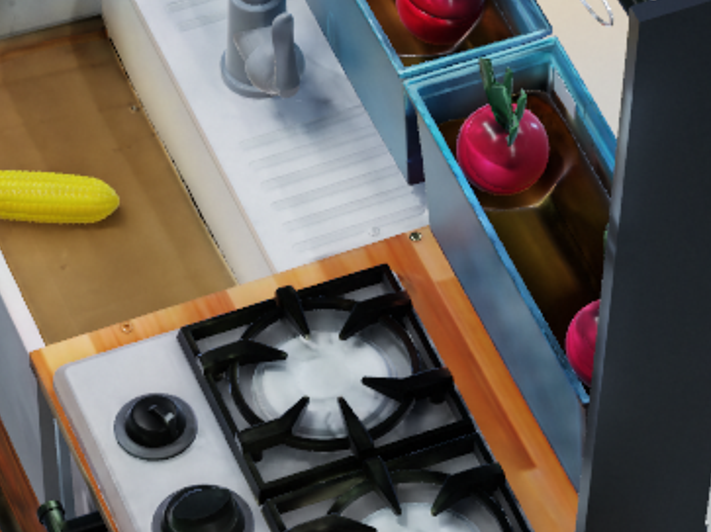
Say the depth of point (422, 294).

3.00 meters

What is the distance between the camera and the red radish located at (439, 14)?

2.94 meters

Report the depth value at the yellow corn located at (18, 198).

3.13 meters

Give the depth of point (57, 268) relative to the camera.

3.13 meters

